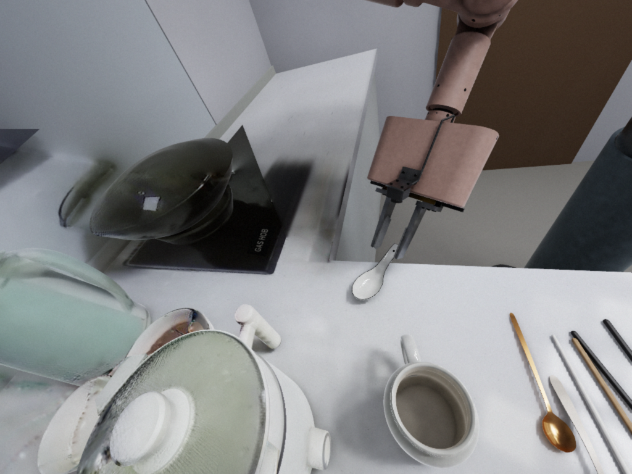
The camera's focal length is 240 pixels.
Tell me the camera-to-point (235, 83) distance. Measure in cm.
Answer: 114.5 cm
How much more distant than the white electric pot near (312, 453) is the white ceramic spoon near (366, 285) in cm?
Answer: 15.8 cm
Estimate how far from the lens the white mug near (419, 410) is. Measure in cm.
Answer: 28.9 cm
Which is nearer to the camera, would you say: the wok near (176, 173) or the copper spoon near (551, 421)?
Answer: the copper spoon
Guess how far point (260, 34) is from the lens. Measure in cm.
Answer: 133.8 cm
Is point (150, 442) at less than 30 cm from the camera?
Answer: yes
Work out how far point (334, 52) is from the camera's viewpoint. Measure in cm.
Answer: 133.0 cm
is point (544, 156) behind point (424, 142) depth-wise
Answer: yes
